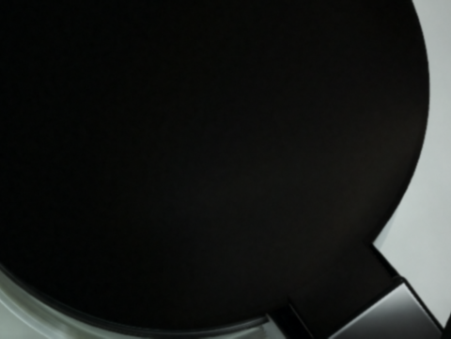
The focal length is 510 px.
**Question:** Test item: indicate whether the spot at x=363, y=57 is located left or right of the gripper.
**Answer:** Right, judging by the image.

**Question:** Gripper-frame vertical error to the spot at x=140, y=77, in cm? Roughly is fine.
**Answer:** The gripper should go 2 centimeters up.

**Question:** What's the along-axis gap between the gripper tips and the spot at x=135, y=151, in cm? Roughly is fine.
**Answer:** About 3 centimeters.

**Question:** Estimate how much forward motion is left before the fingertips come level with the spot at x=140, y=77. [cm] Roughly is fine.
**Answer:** 4 centimeters along the approach axis.

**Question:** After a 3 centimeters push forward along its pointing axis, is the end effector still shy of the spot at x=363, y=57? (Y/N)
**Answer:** Y

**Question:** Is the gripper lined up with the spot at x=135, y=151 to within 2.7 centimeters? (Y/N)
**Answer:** Y

